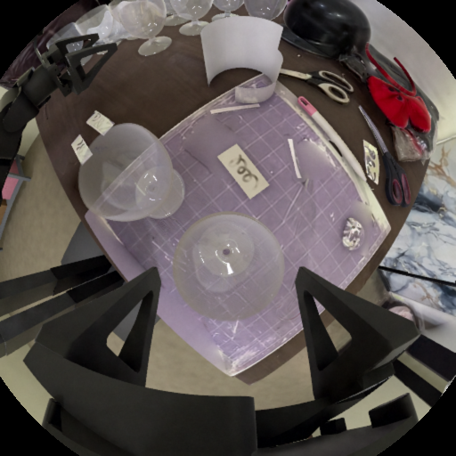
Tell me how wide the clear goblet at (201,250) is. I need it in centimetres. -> Looks like 7.9 cm.
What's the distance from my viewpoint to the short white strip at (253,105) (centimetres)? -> The camera is 21.8 cm from the short white strip at (253,105).
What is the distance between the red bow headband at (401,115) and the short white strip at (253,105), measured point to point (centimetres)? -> Looks like 27.7 cm.
